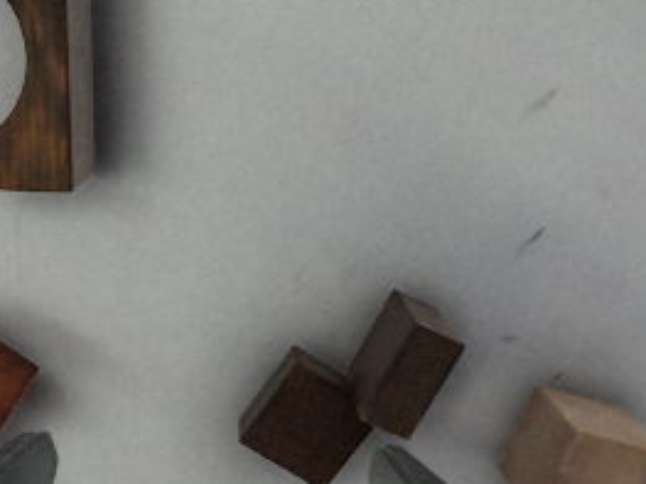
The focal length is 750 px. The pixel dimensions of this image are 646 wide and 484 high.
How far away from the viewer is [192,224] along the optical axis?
0.207m

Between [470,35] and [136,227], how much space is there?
0.101m

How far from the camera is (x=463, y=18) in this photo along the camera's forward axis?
0.668 feet

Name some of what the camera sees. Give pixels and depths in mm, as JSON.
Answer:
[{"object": "light wooden cube", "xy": [583, 477], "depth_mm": 204}]

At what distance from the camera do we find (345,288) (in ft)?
0.711

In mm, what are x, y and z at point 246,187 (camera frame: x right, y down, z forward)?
(-22, -14, 207)

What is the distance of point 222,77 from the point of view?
0.655 feet

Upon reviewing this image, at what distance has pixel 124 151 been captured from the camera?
7.90 inches

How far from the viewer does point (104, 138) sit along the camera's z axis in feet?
0.654

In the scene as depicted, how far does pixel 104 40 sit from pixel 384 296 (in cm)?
10.3

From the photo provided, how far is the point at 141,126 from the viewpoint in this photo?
0.656ft

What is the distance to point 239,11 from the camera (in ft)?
0.644

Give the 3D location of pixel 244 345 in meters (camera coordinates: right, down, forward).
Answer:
(-0.024, 0.031, 0.217)

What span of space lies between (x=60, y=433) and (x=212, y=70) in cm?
11.6

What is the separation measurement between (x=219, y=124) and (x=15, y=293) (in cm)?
7.6
